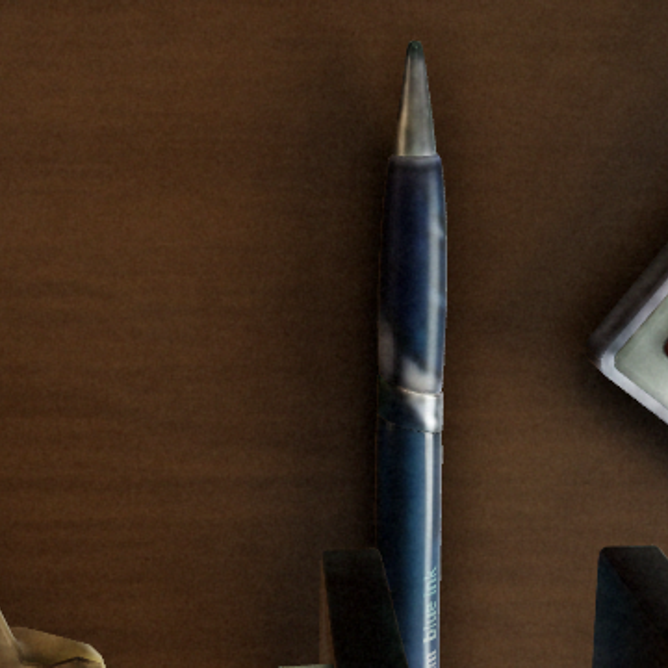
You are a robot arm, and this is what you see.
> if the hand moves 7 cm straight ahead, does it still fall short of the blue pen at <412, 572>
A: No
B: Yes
A
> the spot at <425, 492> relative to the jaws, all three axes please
0.1 cm left, then 0.1 cm up, then 4.4 cm forward
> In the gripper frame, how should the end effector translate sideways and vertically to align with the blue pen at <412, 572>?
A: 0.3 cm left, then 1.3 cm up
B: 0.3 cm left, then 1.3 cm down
B
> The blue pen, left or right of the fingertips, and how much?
0.3 cm left
